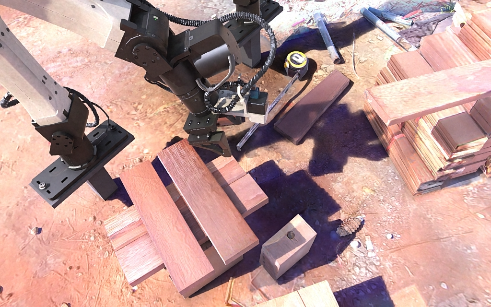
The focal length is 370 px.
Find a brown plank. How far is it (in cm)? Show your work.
Pixel: (197, 181)
Edges: (191, 209), (223, 189)
Size in the image = √((223 − 191)² + (209 − 189)²) = 38 px
Physical size ≈ 6.5 cm
Distance from the camera = focal length × physical size / size in the image = 370 × 6.5 / 38 = 63.3 cm
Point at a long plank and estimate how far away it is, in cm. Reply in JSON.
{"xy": [420, 103], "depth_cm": 54.0}
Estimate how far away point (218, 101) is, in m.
0.618
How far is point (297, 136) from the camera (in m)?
0.917
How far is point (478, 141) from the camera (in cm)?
68.8
